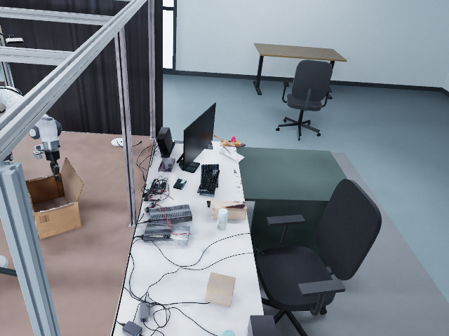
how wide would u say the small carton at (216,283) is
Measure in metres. Around 0.14 m, I'd say.
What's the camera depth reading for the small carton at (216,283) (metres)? The small carton at (216,283) sits about 1.81 m away.
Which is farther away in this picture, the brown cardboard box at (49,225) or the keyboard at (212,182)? That's the keyboard.
